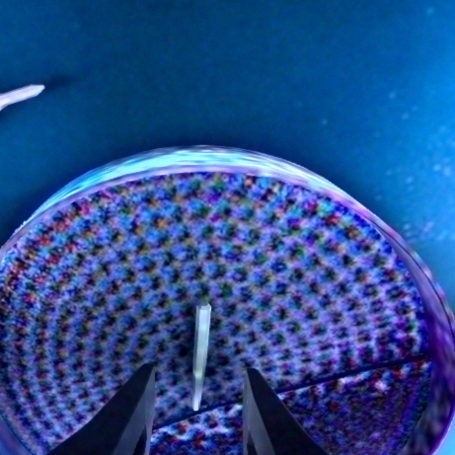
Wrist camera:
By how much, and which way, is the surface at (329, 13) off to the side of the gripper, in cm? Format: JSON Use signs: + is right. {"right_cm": 2.9}
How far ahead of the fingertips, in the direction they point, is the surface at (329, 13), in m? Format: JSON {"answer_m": 0.019}
